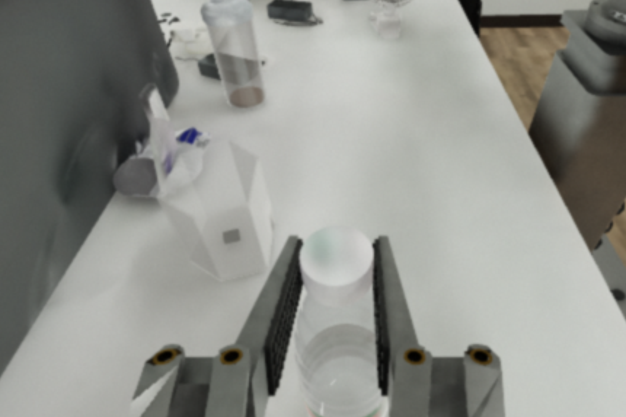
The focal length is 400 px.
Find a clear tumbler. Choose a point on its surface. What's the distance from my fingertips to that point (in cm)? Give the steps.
Where the fingertips would meet: at (338, 259), depth: about 19.2 cm
Clear tumbler: at (245, 54), depth: about 61.6 cm
Ahead = object depth - fingertip depth = 61.6 - 19.2 = 42.4 cm
Right of the fingertips: about -16.6 cm
Down from the fingertips: about -23.3 cm
Straight-line distance = sqrt(ahead^2 + right^2 + down^2) = sqrt(42.4^2 + (-16.6)^2 + (-23.3)^2) = 51.1 cm
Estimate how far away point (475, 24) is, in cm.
140.5
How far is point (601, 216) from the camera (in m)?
0.679
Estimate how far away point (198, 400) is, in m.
0.109
